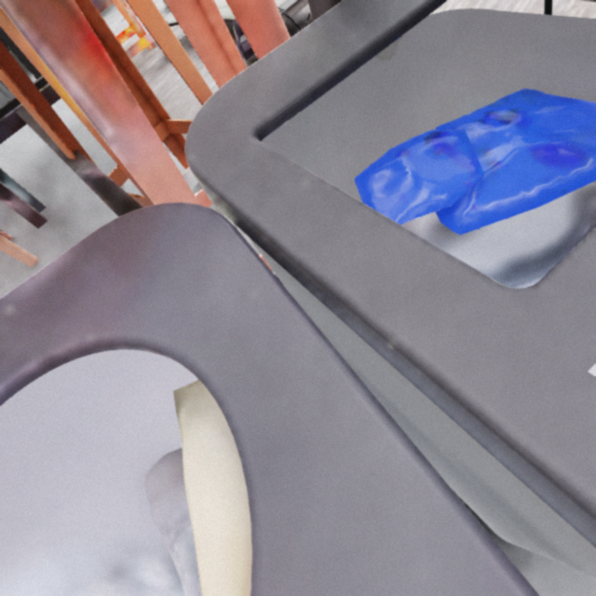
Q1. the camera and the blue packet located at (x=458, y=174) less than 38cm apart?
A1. Yes.

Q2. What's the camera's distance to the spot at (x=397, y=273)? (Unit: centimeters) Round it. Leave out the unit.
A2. 15

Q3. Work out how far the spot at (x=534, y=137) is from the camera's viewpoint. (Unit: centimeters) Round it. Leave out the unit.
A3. 27

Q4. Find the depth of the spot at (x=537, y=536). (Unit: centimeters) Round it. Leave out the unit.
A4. 23

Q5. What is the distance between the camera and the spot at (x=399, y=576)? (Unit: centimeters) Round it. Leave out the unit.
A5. 10

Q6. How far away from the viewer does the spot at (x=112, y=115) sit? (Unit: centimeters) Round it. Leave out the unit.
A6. 42

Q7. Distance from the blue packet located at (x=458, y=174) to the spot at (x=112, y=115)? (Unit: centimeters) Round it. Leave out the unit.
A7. 37

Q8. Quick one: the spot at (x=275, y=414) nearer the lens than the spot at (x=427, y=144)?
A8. Yes.

